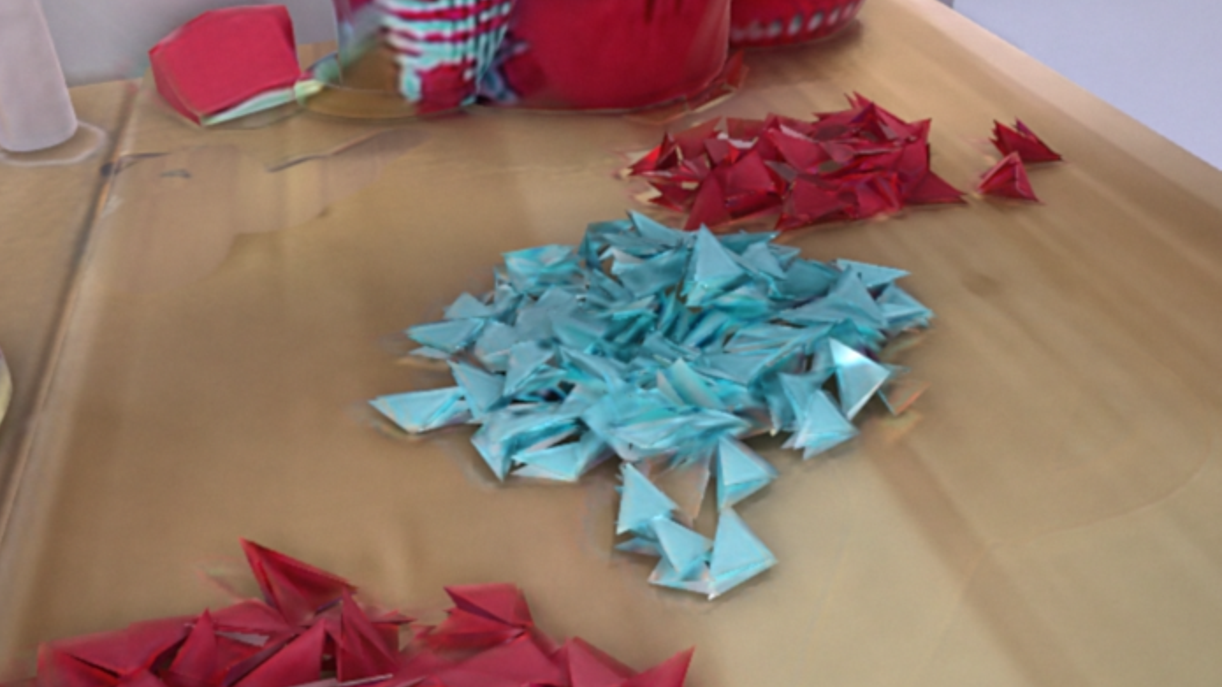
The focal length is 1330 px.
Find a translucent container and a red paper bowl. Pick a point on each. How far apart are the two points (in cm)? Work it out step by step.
Translucent container: pixel (11, 16), depth ≈ 57.0 cm
Red paper bowl: pixel (639, 44), depth ≈ 54.0 cm
Gap in the image plane ≈ 26.8 cm
Depth gap = 57.0 - 54.0 = 3.0 cm
Straight-line distance = √(gap in the image plane² + depth gap²) = √(26.8² + 3.0²) = 27.0 cm
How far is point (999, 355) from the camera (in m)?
0.366
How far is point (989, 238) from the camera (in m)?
0.427
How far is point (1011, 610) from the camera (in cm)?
28.0
